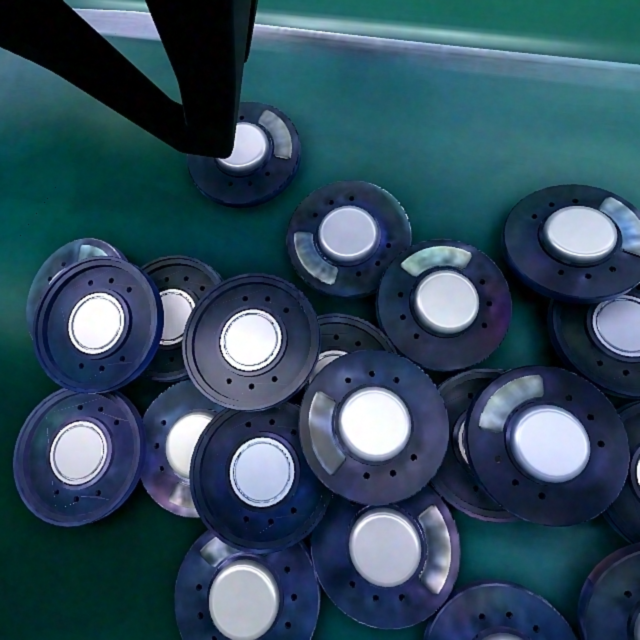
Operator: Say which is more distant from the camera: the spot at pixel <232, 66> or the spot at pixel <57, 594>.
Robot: the spot at pixel <57, 594>
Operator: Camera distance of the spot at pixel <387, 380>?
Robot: approx. 4.1 in
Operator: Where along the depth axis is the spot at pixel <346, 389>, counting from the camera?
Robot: approx. 4.0 in
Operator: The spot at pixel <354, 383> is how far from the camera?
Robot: approx. 4.1 in
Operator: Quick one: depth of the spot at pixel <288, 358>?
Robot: approx. 4.2 in
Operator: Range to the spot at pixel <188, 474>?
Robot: approx. 4.2 in
